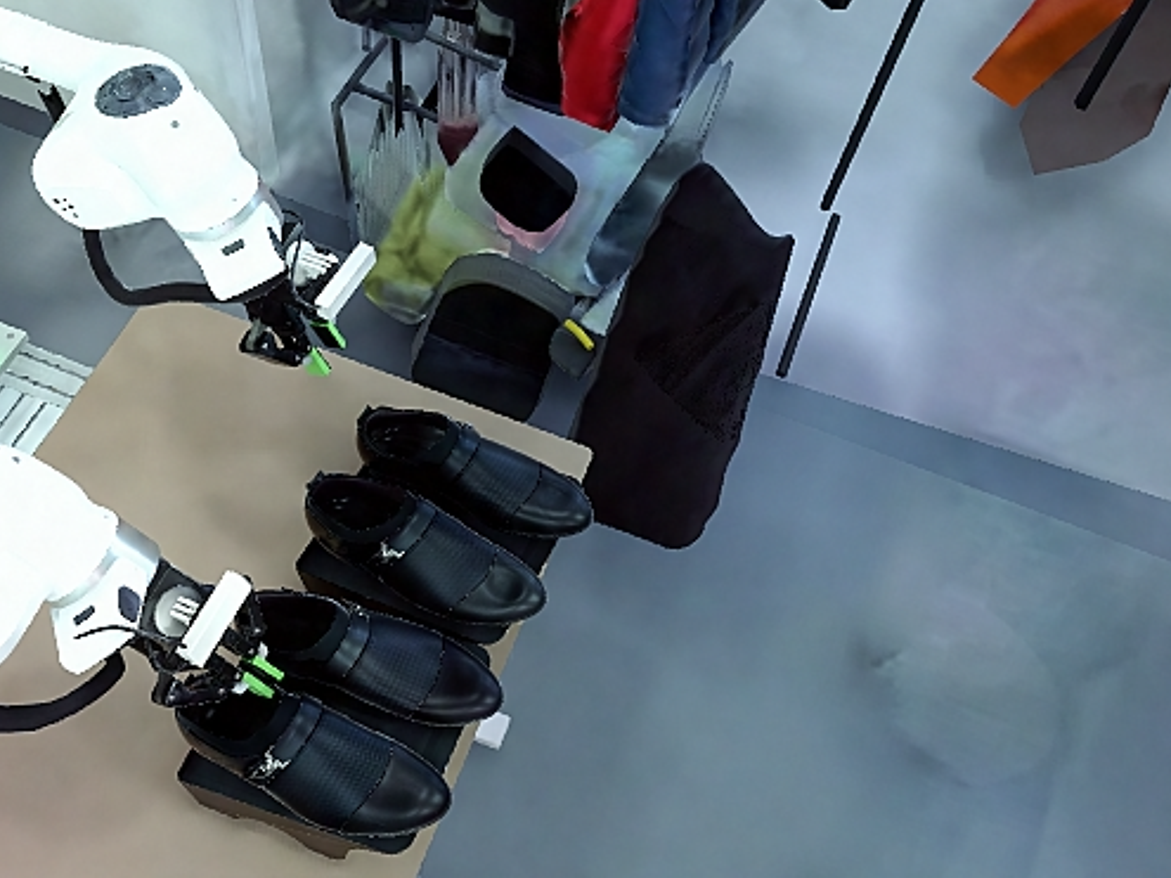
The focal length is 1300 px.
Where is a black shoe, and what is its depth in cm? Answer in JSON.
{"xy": [306, 767], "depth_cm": 118.0}
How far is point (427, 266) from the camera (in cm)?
254.4
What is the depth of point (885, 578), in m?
2.54
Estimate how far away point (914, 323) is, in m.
2.90
